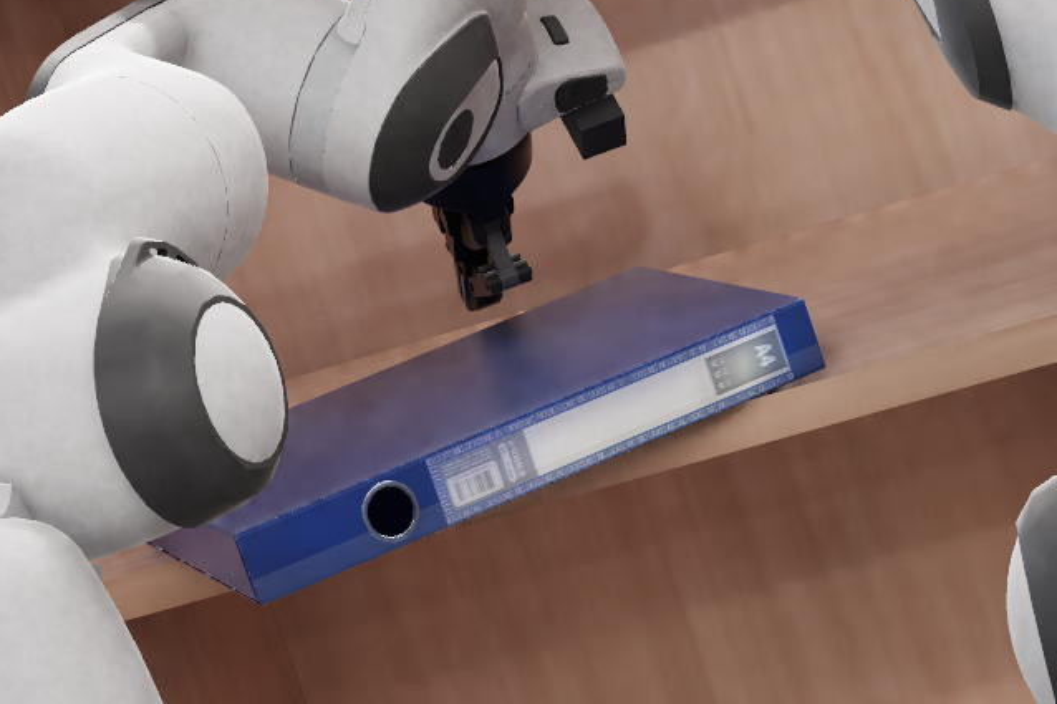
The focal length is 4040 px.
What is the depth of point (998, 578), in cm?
246.1
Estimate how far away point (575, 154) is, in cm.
243.8
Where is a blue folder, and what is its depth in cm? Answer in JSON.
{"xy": [660, 333], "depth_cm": 209.4}
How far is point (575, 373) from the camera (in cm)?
207.1
